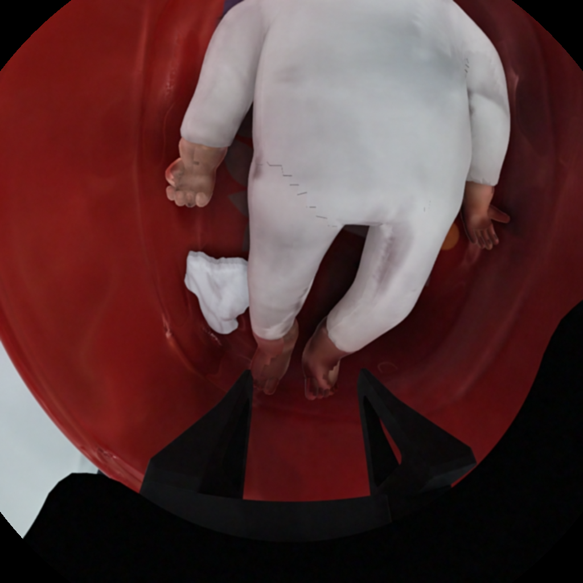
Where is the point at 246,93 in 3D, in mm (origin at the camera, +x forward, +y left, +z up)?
(129, 30, 131)

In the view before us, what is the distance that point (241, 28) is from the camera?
0.095m

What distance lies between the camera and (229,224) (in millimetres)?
238

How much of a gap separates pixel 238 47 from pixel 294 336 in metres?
0.240

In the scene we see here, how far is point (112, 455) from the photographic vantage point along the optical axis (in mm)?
174

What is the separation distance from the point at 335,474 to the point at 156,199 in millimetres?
349

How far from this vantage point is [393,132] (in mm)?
103

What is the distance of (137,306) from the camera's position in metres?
0.228

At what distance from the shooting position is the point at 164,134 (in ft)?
0.619

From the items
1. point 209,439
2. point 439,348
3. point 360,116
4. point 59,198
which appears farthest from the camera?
point 439,348

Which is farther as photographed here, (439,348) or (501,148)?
(439,348)

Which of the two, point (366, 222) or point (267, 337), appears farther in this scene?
point (267, 337)

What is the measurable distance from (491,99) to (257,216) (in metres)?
0.184

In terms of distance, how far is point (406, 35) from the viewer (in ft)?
0.239

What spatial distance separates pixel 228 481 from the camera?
2.92 inches

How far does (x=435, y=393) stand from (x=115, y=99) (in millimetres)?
445

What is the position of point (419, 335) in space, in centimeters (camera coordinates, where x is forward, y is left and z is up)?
(24.4, -13.8, -4.7)

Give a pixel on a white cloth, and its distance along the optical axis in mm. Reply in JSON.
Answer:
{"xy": [229, 302], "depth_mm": 255}

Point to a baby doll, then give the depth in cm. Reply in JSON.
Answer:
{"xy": [374, 117], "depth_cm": 10.1}
